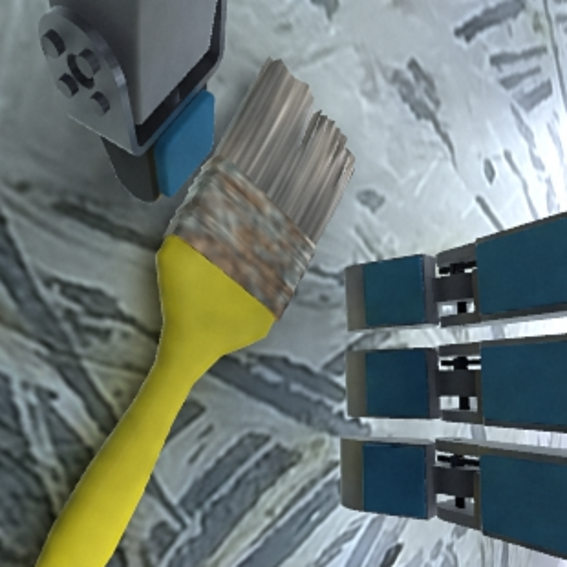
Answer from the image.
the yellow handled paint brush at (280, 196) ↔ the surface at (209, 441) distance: 9.2 centimetres
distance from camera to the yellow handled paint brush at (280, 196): 15.4 centimetres
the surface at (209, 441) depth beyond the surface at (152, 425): 2.6 centimetres
